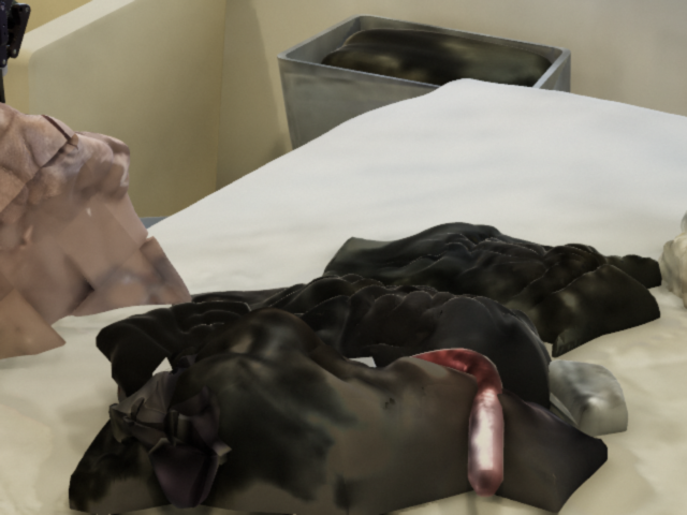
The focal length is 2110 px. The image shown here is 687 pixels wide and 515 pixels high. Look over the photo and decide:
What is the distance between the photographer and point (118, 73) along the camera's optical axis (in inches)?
145.52

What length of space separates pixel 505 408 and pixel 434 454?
0.272 feet

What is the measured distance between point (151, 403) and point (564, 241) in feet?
2.661

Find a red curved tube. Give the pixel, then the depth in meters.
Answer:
(483, 418), 2.031 meters

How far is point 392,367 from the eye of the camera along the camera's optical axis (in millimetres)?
2047

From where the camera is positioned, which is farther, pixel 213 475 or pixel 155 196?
pixel 155 196

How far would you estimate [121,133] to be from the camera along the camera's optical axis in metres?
3.744

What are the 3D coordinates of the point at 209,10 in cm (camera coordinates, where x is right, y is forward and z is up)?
(-24.7, 390.3, 45.7)

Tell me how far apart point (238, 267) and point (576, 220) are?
1.521ft

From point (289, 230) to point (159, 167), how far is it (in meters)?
1.216

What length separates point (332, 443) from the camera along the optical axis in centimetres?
199.9

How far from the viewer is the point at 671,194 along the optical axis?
2834 mm

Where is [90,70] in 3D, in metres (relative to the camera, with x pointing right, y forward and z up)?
(-0.434, 3.623, 0.321)

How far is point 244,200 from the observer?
278.6cm

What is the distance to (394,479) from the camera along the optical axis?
2.025 m

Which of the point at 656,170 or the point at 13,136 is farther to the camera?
the point at 656,170

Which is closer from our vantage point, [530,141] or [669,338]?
[669,338]

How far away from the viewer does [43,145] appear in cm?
221.8
